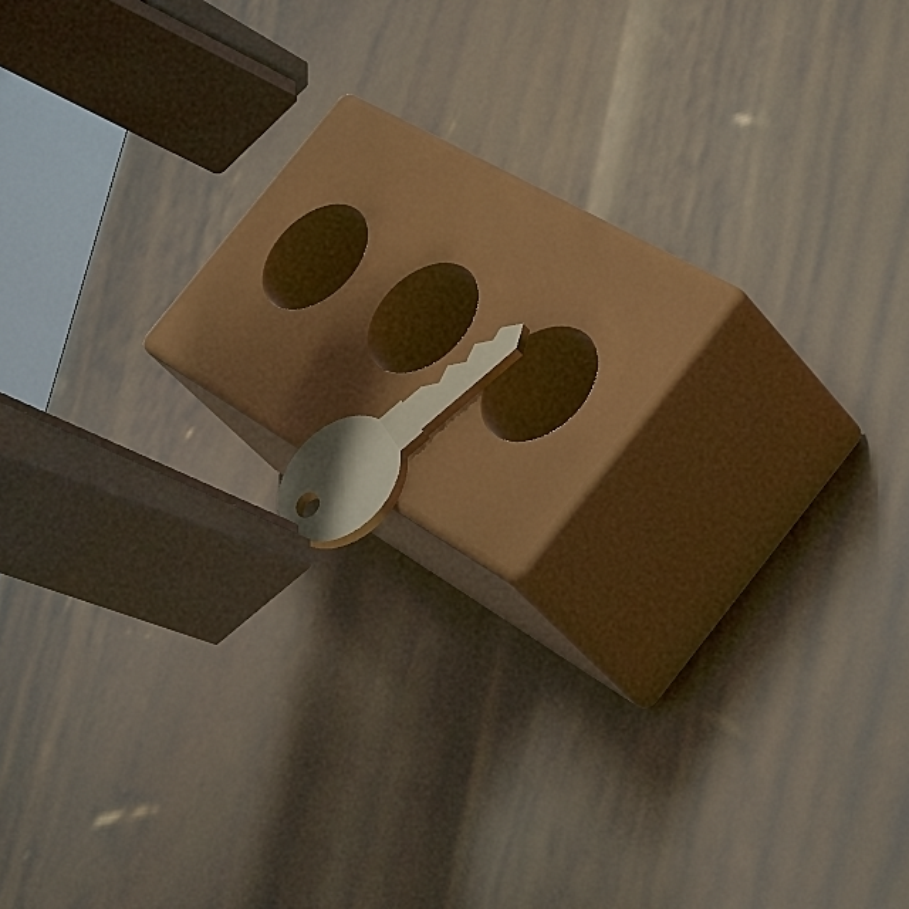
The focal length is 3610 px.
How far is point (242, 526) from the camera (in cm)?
46.1
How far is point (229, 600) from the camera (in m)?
0.470
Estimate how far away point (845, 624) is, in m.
0.514
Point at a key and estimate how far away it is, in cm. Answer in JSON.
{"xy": [360, 473], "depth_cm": 52.2}
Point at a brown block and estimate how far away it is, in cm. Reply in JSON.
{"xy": [635, 442], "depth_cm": 50.2}
